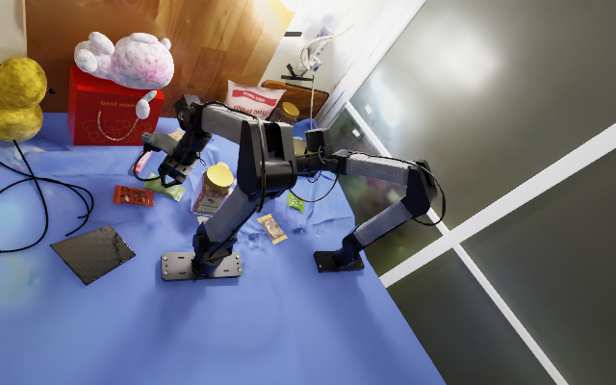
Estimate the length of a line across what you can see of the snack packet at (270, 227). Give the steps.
Real size ≈ 9.9 cm
Edges: (263, 216), (280, 241)
Size in the image = √((280 − 263)² + (241 − 216)²) = 30 px
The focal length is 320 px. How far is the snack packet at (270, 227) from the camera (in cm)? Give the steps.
Depth = focal length × real size ÷ size in the image = 320 × 9.9 ÷ 30 = 105.6 cm
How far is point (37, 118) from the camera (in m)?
0.731
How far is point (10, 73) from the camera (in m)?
0.640
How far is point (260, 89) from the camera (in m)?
1.121
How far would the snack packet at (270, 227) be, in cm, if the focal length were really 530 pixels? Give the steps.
Depth = focal length × real size ÷ size in the image = 530 × 9.9 ÷ 30 = 174.9 cm
